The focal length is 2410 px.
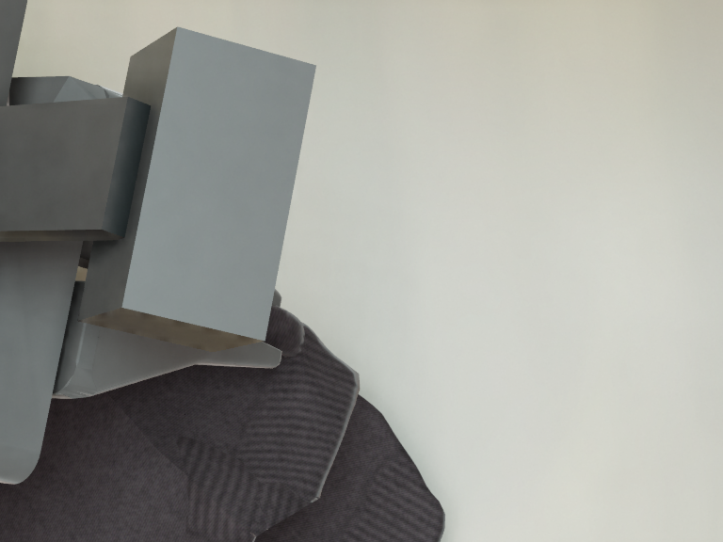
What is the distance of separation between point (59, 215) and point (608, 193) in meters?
0.234

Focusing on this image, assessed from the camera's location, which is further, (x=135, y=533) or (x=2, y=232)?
(x=135, y=533)

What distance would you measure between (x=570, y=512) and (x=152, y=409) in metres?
0.115

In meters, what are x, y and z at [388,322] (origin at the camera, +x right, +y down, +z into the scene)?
(0.006, 0.012, 0.559)

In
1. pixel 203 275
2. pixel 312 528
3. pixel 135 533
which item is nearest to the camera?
pixel 203 275

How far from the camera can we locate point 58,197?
356 mm

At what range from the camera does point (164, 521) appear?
0.477m

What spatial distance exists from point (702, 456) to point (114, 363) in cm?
18.1

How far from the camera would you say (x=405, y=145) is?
0.567m

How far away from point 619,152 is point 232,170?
0.231m

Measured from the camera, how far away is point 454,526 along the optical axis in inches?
21.67

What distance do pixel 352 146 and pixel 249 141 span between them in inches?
8.45

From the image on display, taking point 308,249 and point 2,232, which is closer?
point 2,232

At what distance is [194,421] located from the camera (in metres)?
0.485

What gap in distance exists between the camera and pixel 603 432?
21.84 inches

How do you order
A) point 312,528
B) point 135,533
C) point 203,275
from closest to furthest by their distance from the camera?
point 203,275 → point 135,533 → point 312,528

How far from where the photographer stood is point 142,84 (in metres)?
0.361

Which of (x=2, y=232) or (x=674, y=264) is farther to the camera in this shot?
(x=674, y=264)

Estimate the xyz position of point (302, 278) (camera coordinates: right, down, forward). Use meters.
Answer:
(-0.014, 0.002, 0.560)

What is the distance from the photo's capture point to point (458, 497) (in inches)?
21.72

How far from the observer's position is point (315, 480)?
485 mm

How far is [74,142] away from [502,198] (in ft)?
0.726

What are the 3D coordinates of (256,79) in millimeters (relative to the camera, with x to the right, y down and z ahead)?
(-15, -28, 354)
